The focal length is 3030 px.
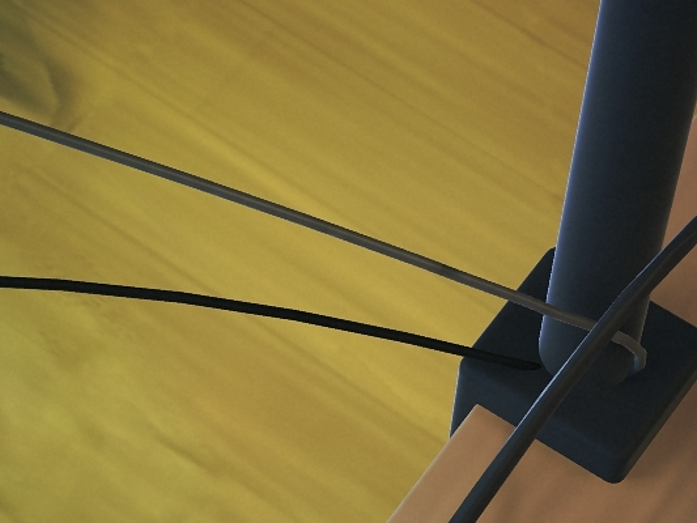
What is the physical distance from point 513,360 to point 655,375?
0.044 m

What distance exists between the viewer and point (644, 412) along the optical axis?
0.913m

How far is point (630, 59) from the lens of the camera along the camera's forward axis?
0.779 metres

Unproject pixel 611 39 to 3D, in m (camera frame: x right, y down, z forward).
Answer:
(0.068, -0.057, 0.780)

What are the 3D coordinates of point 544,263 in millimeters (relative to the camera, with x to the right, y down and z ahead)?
(61, 1, 941)

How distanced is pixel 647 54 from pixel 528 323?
17.1 centimetres

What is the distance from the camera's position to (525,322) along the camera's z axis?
0.929 metres

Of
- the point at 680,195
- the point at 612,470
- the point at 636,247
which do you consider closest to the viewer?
the point at 636,247

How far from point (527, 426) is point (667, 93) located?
97mm

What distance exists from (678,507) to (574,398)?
0.148 ft

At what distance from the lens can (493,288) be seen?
0.855m

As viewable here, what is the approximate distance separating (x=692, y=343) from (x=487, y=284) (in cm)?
10.0

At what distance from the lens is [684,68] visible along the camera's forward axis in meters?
0.783

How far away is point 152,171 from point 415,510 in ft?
0.511

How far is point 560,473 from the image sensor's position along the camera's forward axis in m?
0.917

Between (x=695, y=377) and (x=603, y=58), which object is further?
(x=695, y=377)

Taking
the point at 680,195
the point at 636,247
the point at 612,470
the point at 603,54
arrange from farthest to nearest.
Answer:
the point at 680,195
the point at 612,470
the point at 636,247
the point at 603,54

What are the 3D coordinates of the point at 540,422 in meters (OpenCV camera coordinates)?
(0.048, 0.041, 0.765)

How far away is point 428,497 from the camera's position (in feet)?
2.990

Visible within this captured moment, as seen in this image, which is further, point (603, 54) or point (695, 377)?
point (695, 377)

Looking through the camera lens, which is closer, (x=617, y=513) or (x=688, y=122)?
(x=688, y=122)

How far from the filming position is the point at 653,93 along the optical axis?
78.9 centimetres

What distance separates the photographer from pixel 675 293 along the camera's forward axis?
95.4 centimetres
